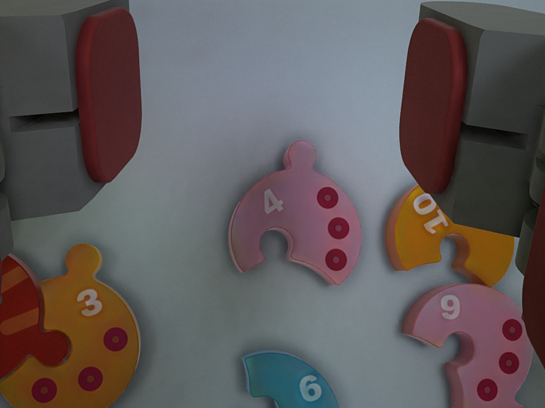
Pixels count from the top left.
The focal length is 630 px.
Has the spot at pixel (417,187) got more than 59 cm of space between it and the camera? No
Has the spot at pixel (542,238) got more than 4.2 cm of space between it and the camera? Yes
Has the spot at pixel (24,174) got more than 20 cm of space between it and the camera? No
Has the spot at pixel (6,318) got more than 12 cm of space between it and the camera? Yes
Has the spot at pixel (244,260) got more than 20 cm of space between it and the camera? Yes
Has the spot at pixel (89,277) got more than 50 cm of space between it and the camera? No
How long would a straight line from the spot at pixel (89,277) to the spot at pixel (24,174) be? Approx. 12.8 cm
